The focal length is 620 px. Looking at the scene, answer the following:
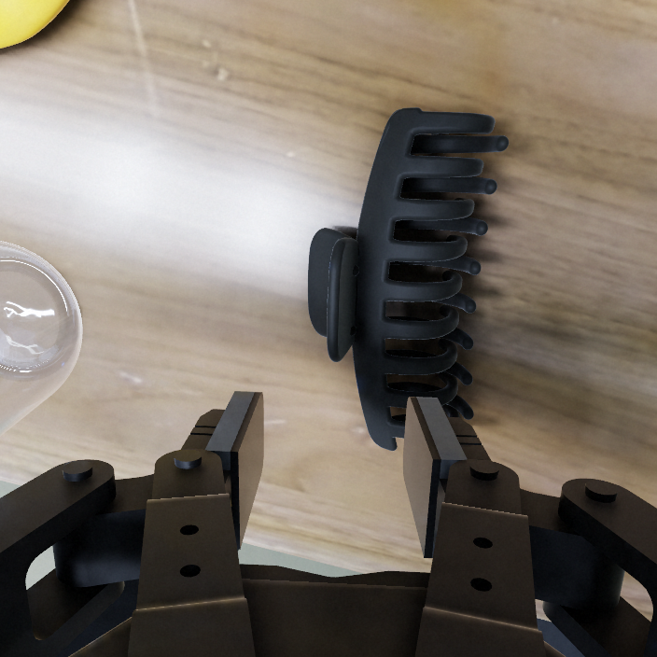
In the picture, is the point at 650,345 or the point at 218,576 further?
the point at 650,345

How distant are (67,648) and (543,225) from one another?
450 millimetres

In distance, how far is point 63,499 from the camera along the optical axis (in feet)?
0.319

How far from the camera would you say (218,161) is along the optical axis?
0.719ft

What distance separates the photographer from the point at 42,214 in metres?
0.224

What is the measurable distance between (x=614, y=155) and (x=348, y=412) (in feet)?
0.420

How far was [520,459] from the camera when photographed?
24.6 cm

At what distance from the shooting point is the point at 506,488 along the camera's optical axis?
0.348 ft

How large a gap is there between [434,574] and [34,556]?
0.059 metres

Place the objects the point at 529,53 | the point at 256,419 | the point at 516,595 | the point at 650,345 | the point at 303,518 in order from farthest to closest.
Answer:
the point at 303,518, the point at 650,345, the point at 529,53, the point at 256,419, the point at 516,595

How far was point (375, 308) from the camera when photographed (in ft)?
0.655

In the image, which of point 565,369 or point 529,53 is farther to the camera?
point 565,369

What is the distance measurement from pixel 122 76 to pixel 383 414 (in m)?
0.144

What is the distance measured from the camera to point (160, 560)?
7.5cm

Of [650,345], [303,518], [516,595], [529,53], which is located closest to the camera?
[516,595]

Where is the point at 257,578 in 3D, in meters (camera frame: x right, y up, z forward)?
(-0.010, -0.034, 0.083)

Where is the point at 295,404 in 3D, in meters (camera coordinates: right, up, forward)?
(-0.013, -0.030, 0.242)

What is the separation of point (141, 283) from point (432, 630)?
193mm

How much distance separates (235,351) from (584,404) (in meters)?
0.134

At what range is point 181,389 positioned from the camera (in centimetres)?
24.1

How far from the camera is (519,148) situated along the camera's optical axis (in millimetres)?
217

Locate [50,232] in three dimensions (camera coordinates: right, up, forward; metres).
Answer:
(-0.101, 0.035, 0.226)

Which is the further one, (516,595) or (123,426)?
(123,426)
